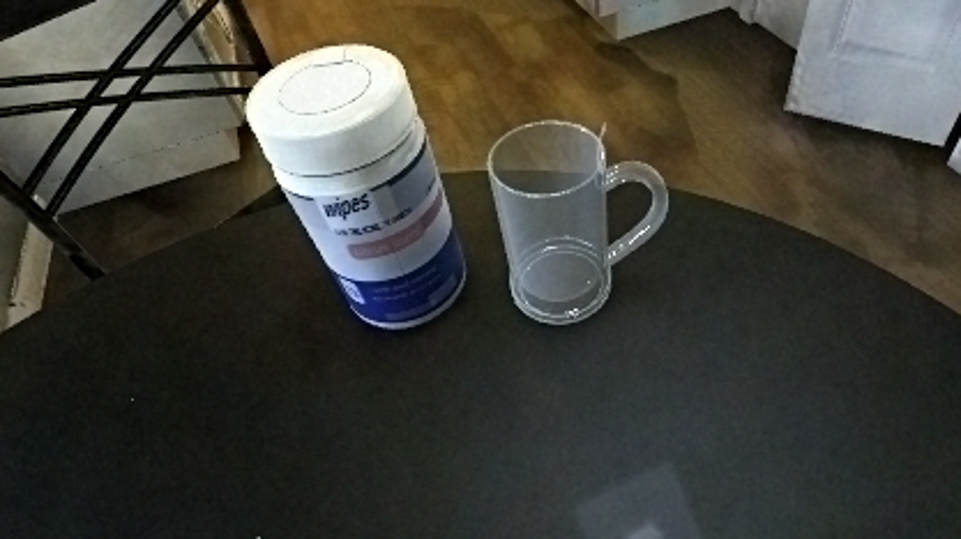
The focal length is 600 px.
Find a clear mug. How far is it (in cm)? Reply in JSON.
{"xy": [558, 166], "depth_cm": 49.4}
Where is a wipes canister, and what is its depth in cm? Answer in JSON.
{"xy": [367, 208], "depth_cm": 41.5}
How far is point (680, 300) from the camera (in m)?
0.525
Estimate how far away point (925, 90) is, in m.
1.639
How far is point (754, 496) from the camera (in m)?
0.411
